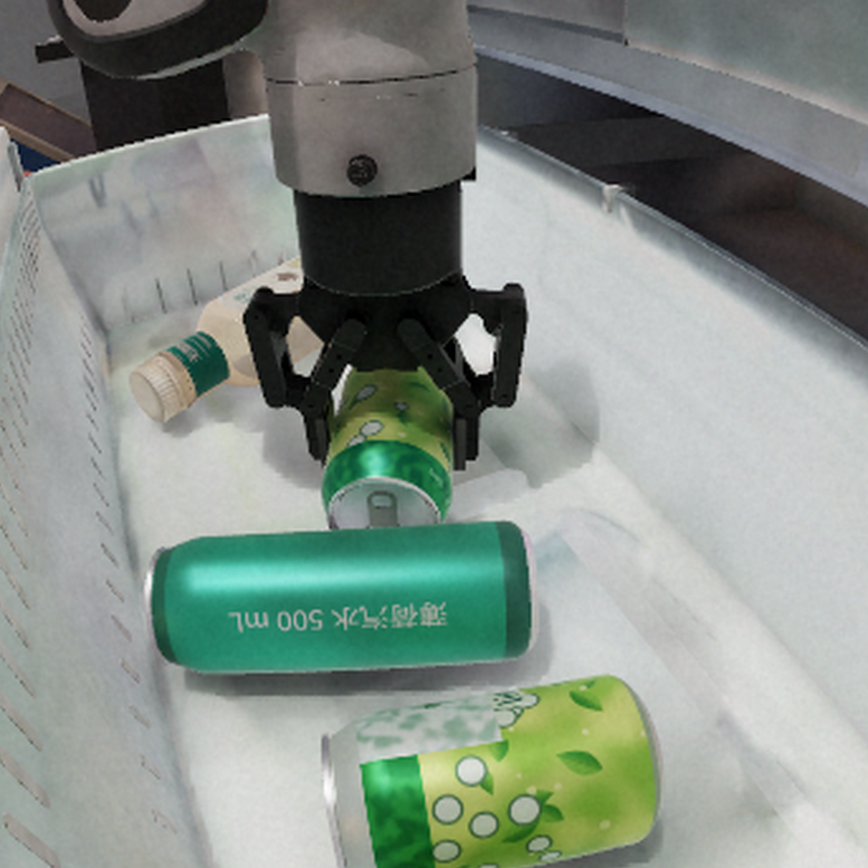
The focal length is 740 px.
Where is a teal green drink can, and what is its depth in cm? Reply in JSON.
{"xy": [251, 621], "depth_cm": 29.1}
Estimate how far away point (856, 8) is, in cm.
17.2
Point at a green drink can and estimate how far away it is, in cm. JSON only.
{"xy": [578, 788], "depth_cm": 22.3}
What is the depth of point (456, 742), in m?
0.23
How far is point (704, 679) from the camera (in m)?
0.32
